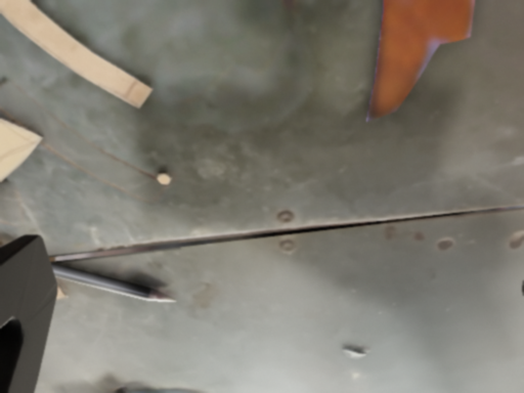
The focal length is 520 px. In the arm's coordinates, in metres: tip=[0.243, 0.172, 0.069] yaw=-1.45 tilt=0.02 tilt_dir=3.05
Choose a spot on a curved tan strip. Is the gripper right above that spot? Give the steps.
Curved tan strip: pixel (13, 11)
Going straight down, the gripper lands at: (276, 14)
Offset right in the image ≈ -0.107 m
Offset up in the image ≈ 0.002 m
Image right, in the arm's axes = (cos(yaw), sin(yaw)) = (cos(-1.45), sin(-1.45)) = (0.121, -0.993)
Image up, in the arm's axes = (-sin(yaw), cos(yaw)) = (0.993, 0.121)
Move = offset right * image right + offset up * image up = -0.107 * (0.121, -0.993) + 0.002 * (0.993, 0.121) = (-0.011, 0.106) m
Goal = tip + move = (0.243, 0.172) + (-0.011, 0.106) = (0.232, 0.278) m
Distance to move = sqrt((-0.011)^2 + 0.106^2) = 0.107 m
Lined up (within 0.02 m)? 0.107 >= 0.02, so no
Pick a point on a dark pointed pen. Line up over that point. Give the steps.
Dark pointed pen: pixel (115, 287)
Going straight down, the gripper lands at: (276, 14)
Offset right in the image ≈ -0.091 m
Offset up in the image ≈ -0.153 m
Image right, in the arm's axes = (cos(yaw), sin(yaw)) = (cos(-1.45), sin(-1.45)) = (0.121, -0.993)
Image up, in the arm's axes = (-sin(yaw), cos(yaw)) = (0.993, 0.121)
Move = offset right * image right + offset up * image up = -0.091 * (0.121, -0.993) + (-0.153) * (0.993, 0.121) = (-0.163, 0.072) m
Goal = tip + move = (0.243, 0.172) + (-0.163, 0.072) = (0.080, 0.244) m
Distance to move = sqrt((-0.163)^2 + 0.072^2) = 0.178 m
Lined up before moving (within 0.02 m)? 0.178 >= 0.02, so no
